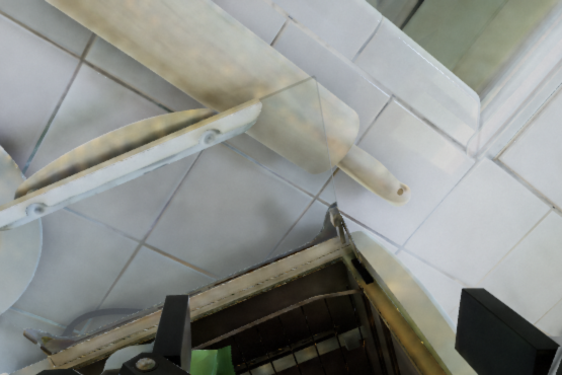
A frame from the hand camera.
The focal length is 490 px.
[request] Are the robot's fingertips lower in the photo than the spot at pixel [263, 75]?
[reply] yes
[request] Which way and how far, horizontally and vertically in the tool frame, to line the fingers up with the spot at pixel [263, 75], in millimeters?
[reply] 4 millimeters to the left; 77 millimeters up
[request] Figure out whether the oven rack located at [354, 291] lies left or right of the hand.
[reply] right
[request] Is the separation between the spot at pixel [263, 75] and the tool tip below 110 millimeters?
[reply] no
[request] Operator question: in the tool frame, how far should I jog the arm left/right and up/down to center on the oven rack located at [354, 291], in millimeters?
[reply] 76 millimeters to the right; 88 millimeters down
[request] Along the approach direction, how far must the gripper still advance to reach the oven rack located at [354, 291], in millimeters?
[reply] 206 millimeters
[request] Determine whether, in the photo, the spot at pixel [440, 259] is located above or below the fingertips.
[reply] above
